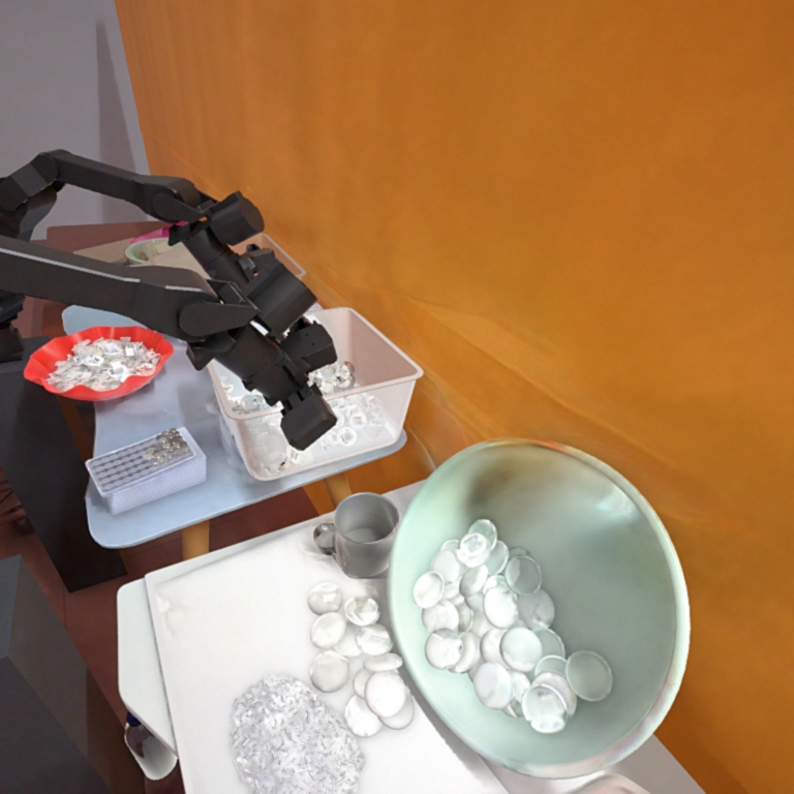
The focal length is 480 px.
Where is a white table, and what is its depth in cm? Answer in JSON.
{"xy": [141, 674], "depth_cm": 54.2}
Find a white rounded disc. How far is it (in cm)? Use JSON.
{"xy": [372, 634], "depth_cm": 57.2}
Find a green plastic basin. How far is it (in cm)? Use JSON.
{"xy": [602, 607], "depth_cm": 51.7}
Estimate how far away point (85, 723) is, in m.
0.69
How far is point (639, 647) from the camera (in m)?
0.48
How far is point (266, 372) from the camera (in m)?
0.55
